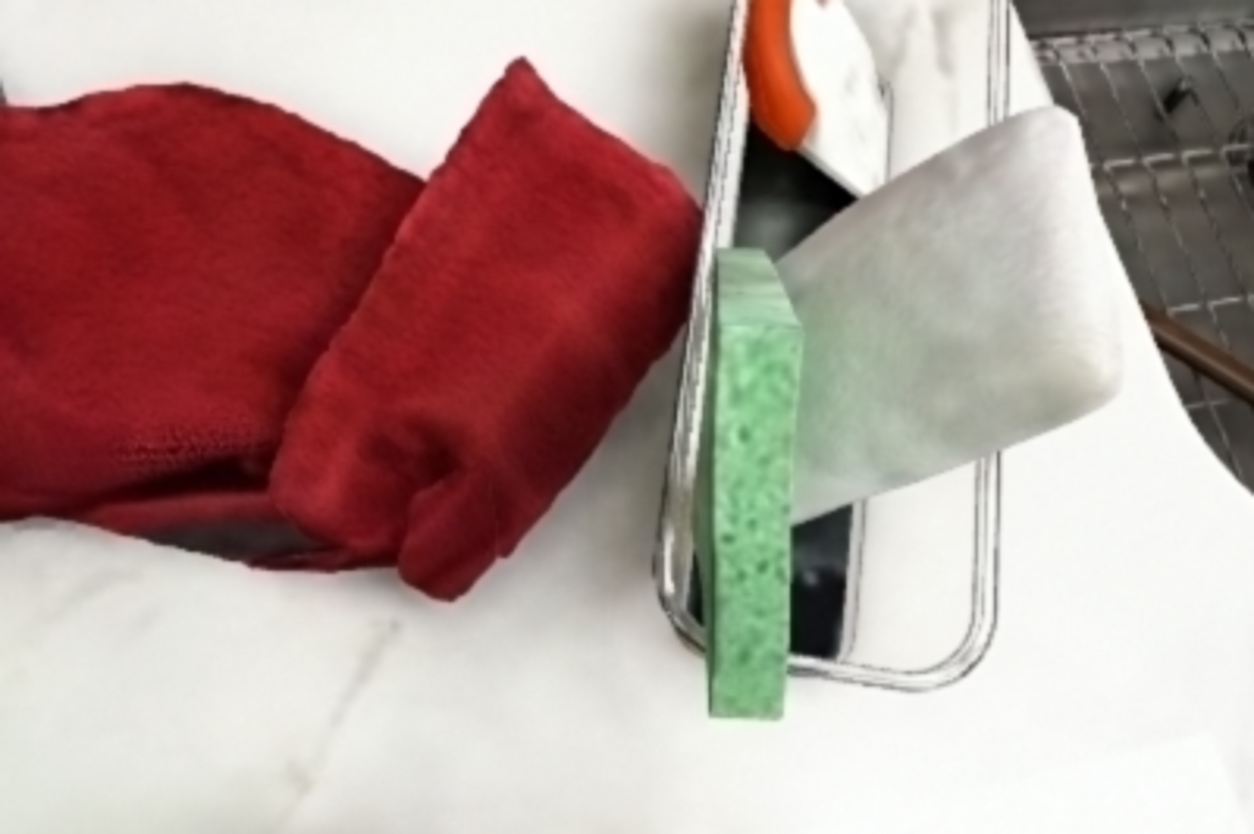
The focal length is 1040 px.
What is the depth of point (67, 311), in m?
0.243
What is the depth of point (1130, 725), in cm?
27.8
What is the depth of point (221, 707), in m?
0.253
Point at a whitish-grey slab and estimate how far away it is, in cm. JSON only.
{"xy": [945, 264], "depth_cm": 21.8}
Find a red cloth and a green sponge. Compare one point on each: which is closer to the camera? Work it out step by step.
Red cloth: at (330, 393), depth ≈ 22.9 cm
Green sponge: at (763, 487), depth ≈ 16.7 cm
Depths: 16.7 < 22.9
Closer: green sponge
